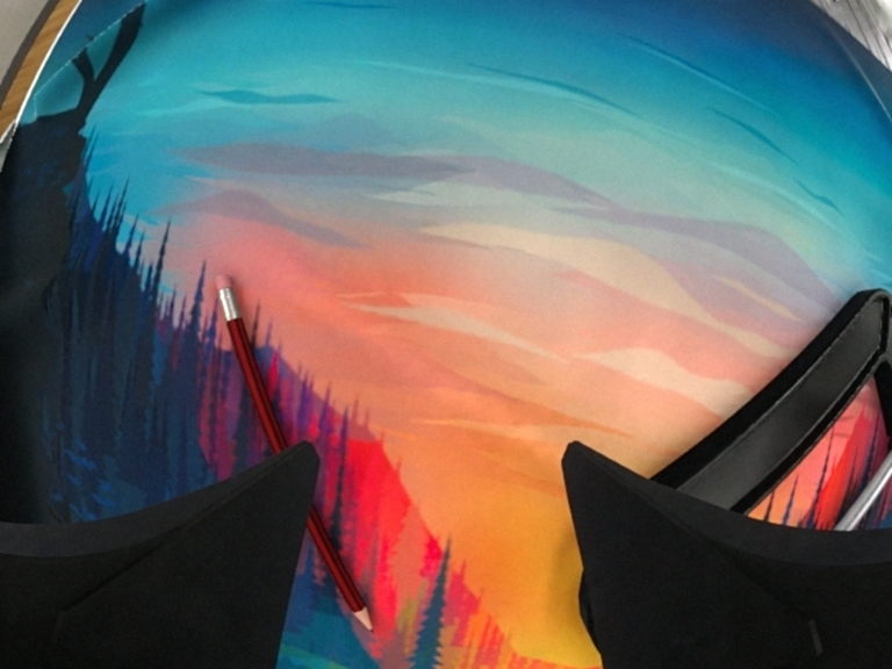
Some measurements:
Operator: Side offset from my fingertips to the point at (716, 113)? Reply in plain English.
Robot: Close to 157 mm to the right.
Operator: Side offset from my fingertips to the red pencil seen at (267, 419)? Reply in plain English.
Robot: Close to 76 mm to the left.
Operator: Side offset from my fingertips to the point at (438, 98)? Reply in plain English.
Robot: Close to 2 mm to the left.
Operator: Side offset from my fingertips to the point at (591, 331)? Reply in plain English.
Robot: Close to 65 mm to the right.
